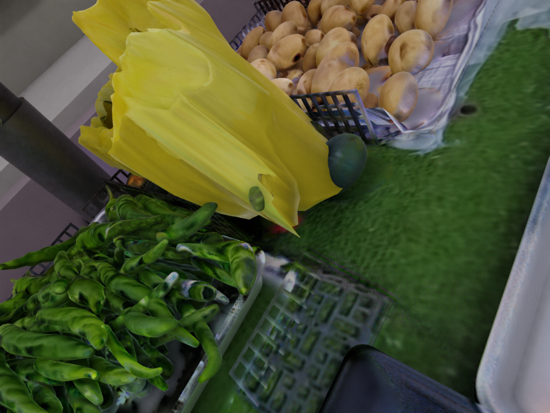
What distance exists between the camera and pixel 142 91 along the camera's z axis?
47.2cm

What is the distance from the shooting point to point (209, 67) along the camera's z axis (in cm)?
47.8

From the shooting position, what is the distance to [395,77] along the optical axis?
0.62m

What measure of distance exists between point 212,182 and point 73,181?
0.82 metres

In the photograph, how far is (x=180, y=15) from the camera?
1.767ft

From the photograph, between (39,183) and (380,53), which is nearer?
(380,53)

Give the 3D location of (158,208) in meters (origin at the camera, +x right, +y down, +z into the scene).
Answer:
(-0.198, 0.004, 0.655)

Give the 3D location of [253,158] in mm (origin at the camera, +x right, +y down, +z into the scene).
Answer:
(-27, -59, 476)

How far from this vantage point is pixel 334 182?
0.57 meters

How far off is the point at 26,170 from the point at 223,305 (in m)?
0.81

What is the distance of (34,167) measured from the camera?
1056 mm

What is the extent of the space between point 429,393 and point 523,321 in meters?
0.12

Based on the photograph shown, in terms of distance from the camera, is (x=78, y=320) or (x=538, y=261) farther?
(x=78, y=320)

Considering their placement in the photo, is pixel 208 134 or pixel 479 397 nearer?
pixel 479 397

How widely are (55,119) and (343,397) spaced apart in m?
1.72

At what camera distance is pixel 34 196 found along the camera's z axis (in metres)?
1.57

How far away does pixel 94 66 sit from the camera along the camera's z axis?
184.3 cm

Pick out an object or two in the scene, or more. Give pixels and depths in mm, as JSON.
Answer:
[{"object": "long green pepper", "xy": [13, 342], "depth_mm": 538}, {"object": "yellow plastic bag", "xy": [180, 142], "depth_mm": 466}, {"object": "plastic lattice", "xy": [286, 333], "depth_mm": 500}, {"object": "dark green oval produce", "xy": [344, 173], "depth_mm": 559}]
